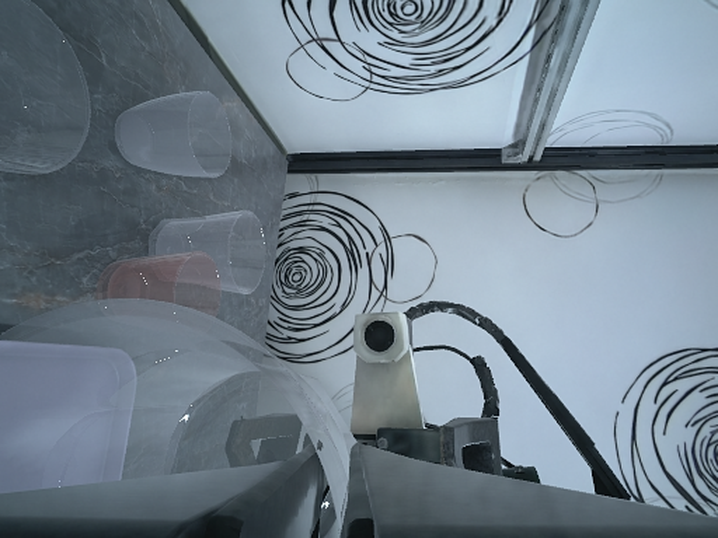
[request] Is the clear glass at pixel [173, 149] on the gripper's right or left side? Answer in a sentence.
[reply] To grasp the clear glass at pixel [173, 149], the jaws have to slide left.
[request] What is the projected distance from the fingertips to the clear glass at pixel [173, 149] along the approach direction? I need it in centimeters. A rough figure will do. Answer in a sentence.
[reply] Depth-wise, along the approach, the clear glass at pixel [173, 149] lies in front of the fingers by 29 cm.
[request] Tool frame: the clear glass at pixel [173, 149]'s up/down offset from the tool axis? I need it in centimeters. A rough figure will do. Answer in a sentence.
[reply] The vertical component of the clear glass at pixel [173, 149]'s offset from the gripper axis, in the wrist image, is 13 cm up.
